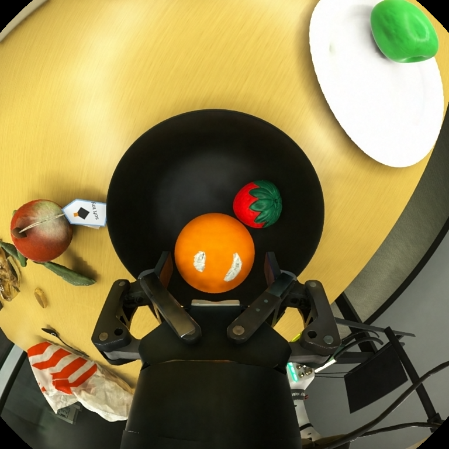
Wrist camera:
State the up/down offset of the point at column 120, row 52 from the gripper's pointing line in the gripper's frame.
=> up: 204mm
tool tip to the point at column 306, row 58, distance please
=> 214mm
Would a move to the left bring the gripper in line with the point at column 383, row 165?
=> nope
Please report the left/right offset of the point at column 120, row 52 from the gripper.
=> left: 96mm
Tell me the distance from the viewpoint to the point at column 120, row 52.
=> 131mm
